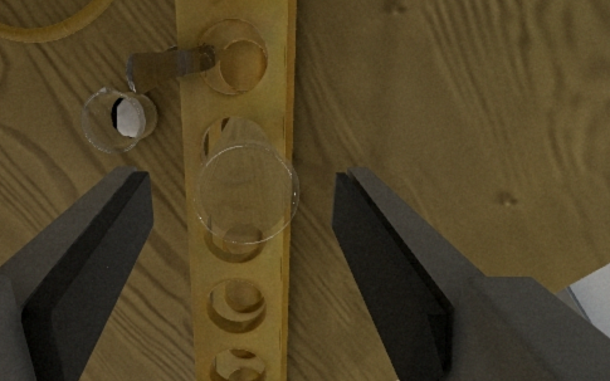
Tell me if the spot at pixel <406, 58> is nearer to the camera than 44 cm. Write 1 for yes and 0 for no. 1
